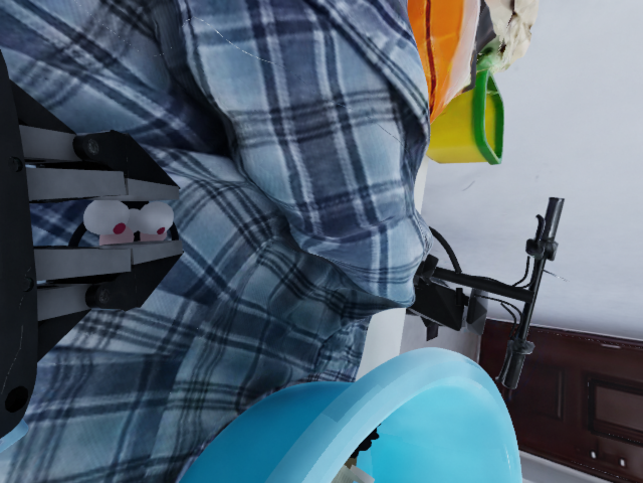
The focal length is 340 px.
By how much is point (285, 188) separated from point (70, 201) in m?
0.100

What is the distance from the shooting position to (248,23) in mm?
135

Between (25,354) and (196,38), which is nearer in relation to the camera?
(25,354)

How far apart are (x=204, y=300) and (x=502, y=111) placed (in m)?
0.509

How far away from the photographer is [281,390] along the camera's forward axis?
0.779ft

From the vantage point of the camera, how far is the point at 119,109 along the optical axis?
0.486ft

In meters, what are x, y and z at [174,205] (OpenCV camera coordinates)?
(-0.085, -0.021, 0.195)

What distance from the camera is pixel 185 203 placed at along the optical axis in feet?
0.658

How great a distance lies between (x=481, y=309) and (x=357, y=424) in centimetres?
121.1

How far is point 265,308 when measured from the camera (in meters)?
0.255

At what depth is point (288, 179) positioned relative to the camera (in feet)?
0.485

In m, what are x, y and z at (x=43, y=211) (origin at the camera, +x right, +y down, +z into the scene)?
(-0.122, -0.013, 0.148)

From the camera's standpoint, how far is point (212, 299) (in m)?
0.217

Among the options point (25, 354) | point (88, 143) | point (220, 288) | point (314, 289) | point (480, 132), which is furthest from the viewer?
point (480, 132)

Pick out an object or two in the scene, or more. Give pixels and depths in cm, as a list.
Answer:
- black hair tie (100, 218): 14.2 cm
- folding bicycle (428, 298): 135.0 cm

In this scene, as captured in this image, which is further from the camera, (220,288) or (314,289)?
(314,289)

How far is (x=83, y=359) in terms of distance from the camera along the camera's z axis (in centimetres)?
16.2

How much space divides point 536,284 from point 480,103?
2.046 ft
